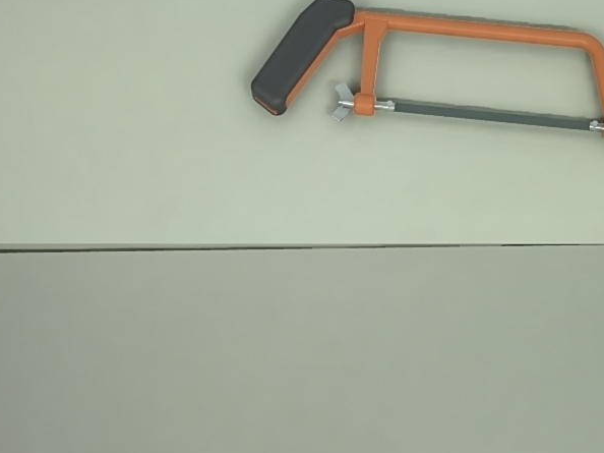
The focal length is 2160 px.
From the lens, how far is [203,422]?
136.8 centimetres

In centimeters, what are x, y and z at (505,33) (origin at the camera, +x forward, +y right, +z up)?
(145.0, 13.7, 13.0)

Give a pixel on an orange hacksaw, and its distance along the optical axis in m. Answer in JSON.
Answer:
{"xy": [292, 71], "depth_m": 1.438}

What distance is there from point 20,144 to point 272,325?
8.54 inches

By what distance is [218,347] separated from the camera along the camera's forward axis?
1387mm

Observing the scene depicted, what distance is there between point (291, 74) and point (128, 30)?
0.126 meters

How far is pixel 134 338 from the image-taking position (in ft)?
4.570

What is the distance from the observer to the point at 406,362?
1.376 m

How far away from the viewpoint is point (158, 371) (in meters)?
1.383

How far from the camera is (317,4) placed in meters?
1.458

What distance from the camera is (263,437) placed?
4.467ft

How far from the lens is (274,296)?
139.9cm

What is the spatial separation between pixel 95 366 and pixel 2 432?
7.2cm

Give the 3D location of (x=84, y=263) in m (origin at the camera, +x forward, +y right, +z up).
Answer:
(1.416, -0.143, -0.024)

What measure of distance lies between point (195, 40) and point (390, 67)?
136 mm
